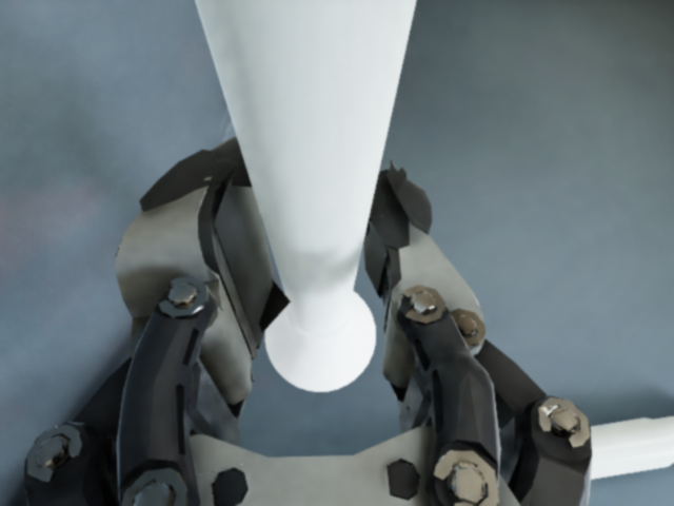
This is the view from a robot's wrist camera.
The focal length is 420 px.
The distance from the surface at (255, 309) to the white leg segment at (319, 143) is 7 cm.
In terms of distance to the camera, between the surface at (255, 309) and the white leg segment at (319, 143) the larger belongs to the surface at (255, 309).
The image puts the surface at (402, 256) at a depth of 10 cm.
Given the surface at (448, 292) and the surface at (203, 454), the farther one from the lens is the surface at (448, 292).
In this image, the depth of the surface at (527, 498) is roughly 7 cm.
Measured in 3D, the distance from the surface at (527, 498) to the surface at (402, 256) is 5 cm.
